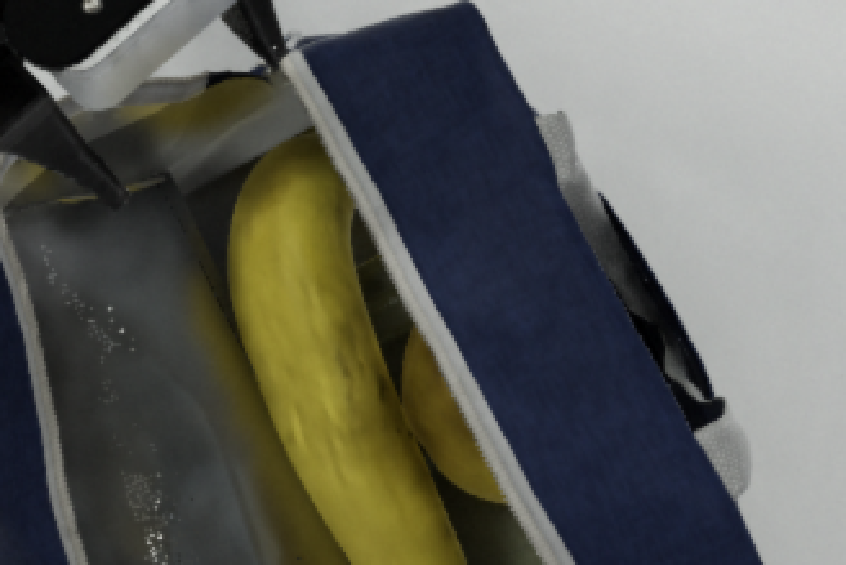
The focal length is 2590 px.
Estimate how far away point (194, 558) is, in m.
0.80
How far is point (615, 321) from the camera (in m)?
0.71
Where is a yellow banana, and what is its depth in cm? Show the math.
Pixel: (282, 241)
Edges: (283, 443), (401, 407)
Span in the image = sqrt((401 - 283)^2 + (443 - 407)^2) = 123 px
Real span: about 4.0 cm
Depth = focal length * real span / span in the image = 2590 * 4.0 / 123 = 84.2 cm
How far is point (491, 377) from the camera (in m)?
0.71
